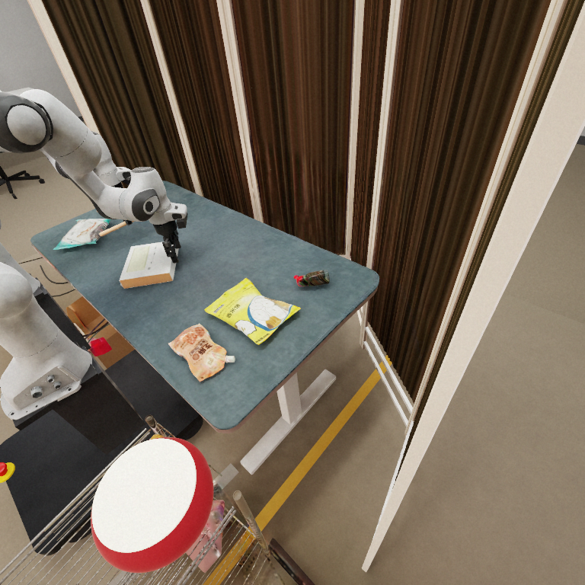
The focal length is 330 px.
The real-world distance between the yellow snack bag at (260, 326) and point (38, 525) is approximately 43.3 inches.
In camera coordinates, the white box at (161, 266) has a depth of 47.0 inches.
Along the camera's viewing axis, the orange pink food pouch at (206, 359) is 35.7 inches out.
